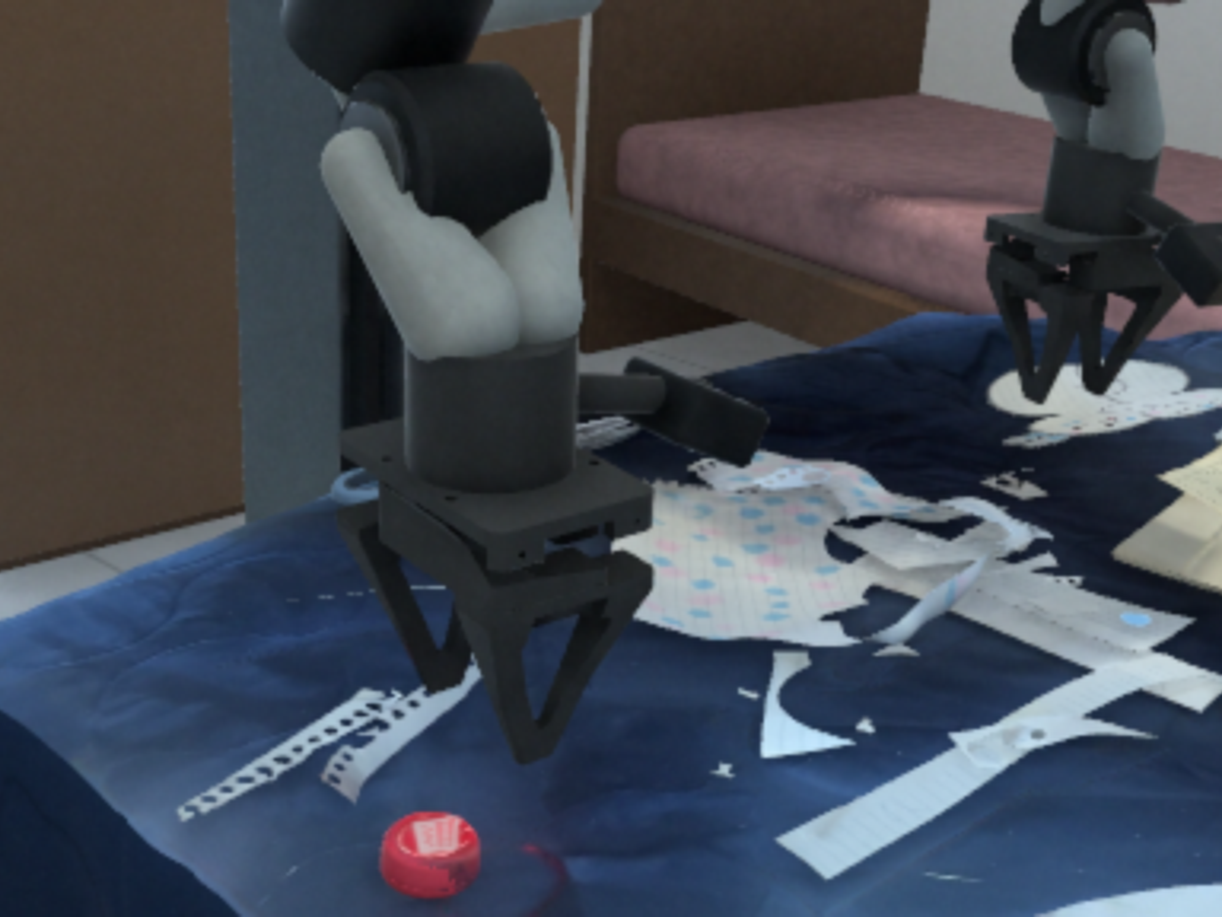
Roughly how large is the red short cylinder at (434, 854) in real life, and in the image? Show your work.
True span ~ 3.5 cm
Opposite edges: (382, 854), (479, 854)
Span in pixels = 479 - 382 = 97 px
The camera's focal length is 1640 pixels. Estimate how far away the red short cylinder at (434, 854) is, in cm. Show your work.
Distance from the camera = focal length * true span / span in pixels = 1640 * 3.5 / 97 = 59.2 cm
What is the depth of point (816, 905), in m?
0.598
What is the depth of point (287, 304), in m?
1.164
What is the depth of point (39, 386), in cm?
221.2
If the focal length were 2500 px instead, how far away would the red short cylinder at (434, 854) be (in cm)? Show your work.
Distance from the camera = focal length * true span / span in pixels = 2500 * 3.5 / 97 = 90.2 cm
